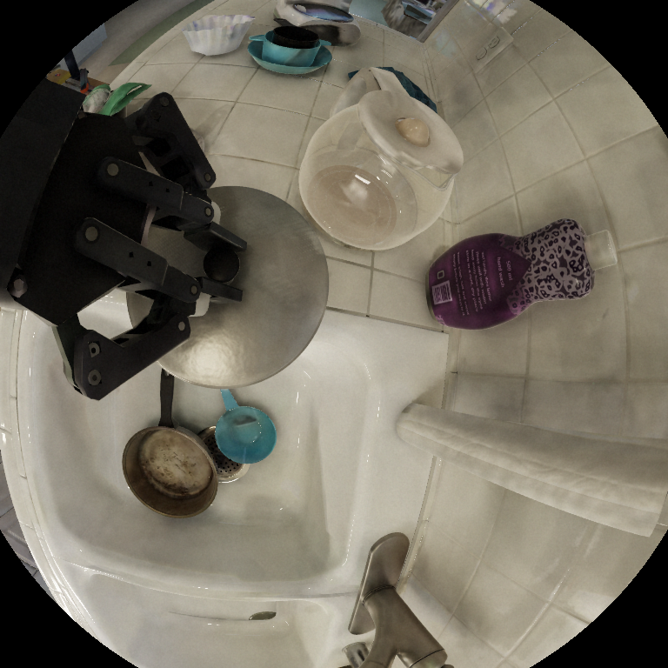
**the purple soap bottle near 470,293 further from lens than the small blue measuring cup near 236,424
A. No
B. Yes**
A.

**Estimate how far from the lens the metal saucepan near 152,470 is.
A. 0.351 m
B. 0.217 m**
A.

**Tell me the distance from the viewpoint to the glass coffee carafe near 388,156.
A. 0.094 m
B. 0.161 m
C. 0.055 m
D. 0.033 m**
B.

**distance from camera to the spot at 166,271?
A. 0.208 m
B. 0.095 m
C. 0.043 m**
B.

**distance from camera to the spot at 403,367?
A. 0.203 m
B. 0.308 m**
B.

